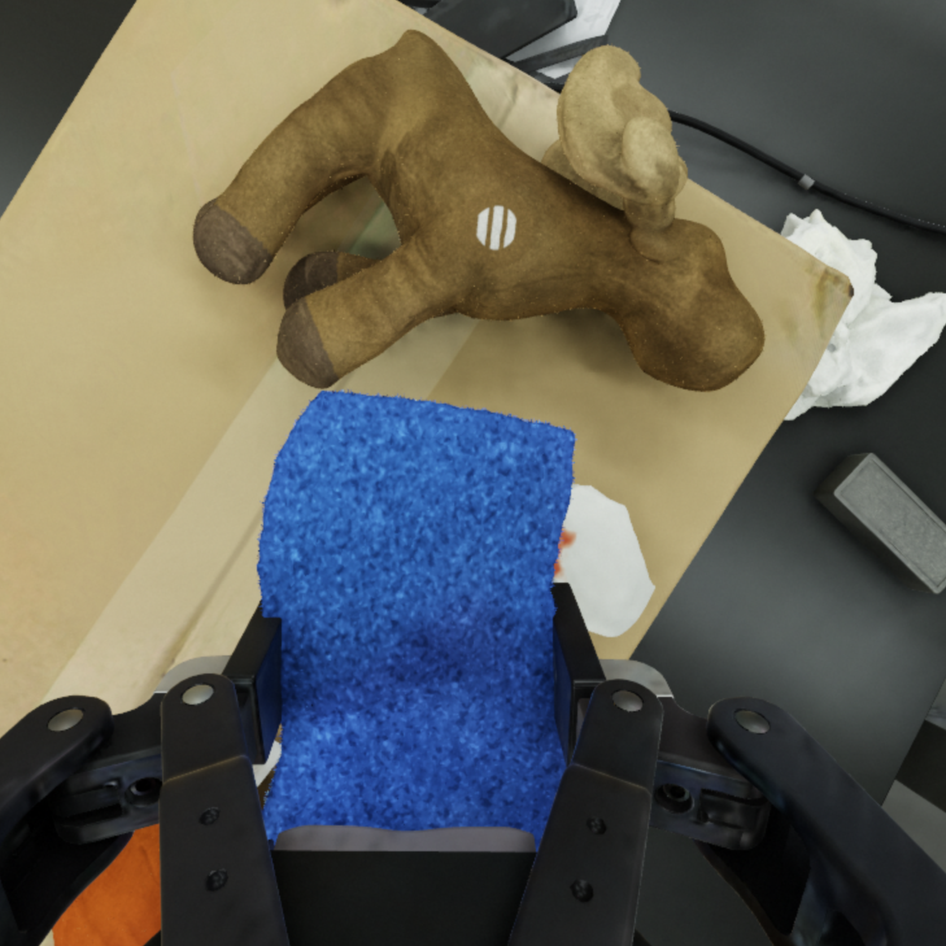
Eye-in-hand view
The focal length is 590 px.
forward reach from the gripper tips to the brown plush toy @ (340, 317) = 9.7 cm
lateral and vertical gripper move to the brown plush toy @ (340, 317) = 3.2 cm to the left and 6.3 cm up
